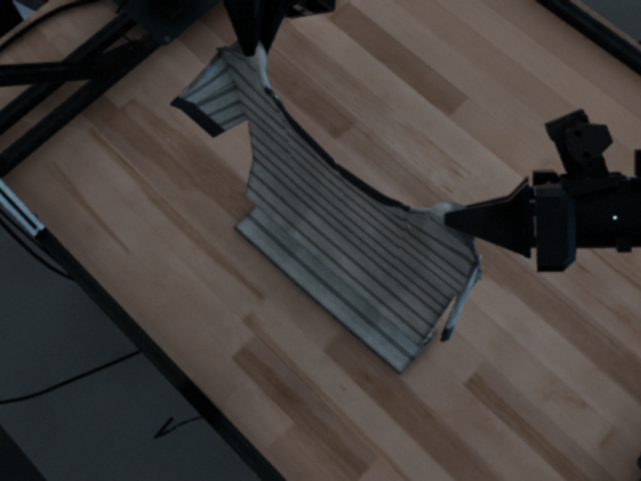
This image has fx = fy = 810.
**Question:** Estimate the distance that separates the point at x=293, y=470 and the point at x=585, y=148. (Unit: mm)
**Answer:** 533

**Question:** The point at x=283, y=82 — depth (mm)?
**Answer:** 1148

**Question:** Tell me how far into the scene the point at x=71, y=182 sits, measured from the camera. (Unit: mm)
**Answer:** 1102

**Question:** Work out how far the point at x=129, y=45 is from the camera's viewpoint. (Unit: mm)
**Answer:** 1144

